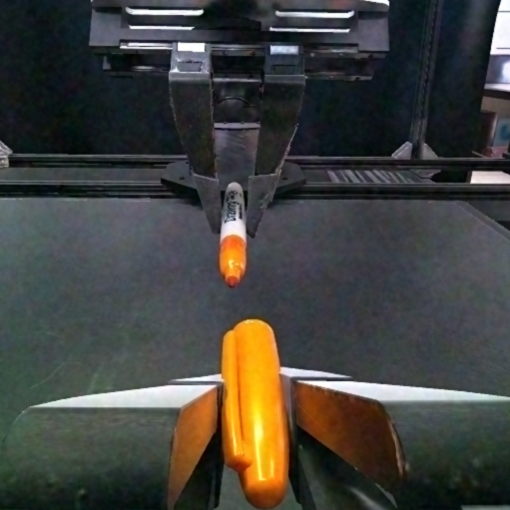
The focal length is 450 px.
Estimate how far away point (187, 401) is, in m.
0.064
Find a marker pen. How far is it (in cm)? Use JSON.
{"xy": [232, 264], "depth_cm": 17.8}
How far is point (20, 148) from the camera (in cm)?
81.4
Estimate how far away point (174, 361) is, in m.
0.300
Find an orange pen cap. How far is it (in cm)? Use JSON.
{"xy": [247, 409], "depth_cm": 9.7}
